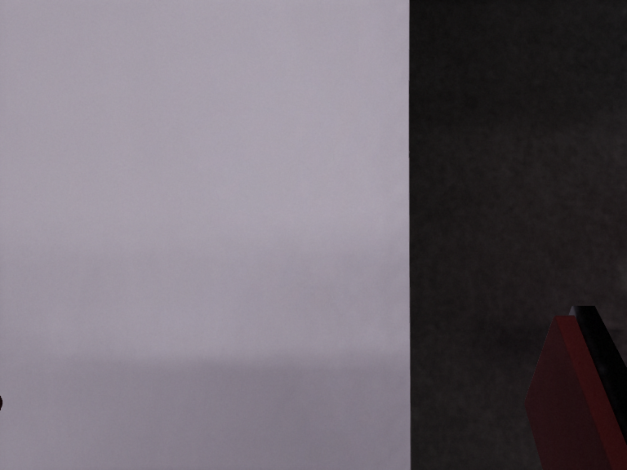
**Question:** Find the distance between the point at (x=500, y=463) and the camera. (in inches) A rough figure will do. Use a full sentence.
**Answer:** The camera sees the point at (x=500, y=463) at a depth of 32in.

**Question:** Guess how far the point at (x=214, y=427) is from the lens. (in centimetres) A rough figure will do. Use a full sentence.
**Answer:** The range from the camera to the point at (x=214, y=427) is 20cm.

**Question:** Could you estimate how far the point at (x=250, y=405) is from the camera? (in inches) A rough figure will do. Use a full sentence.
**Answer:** Looking through the camera, the point at (x=250, y=405) is about 8in away.

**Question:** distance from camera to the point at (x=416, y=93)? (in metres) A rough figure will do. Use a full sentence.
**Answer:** Relative to the camera, the point at (x=416, y=93) sits at a depth of 0.87m.

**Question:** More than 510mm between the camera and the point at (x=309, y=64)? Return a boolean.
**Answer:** false

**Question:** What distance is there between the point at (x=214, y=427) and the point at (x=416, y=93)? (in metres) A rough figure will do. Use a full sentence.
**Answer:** In the real scene, the point at (x=214, y=427) and the point at (x=416, y=93) are separated by 0.74m, point to point.

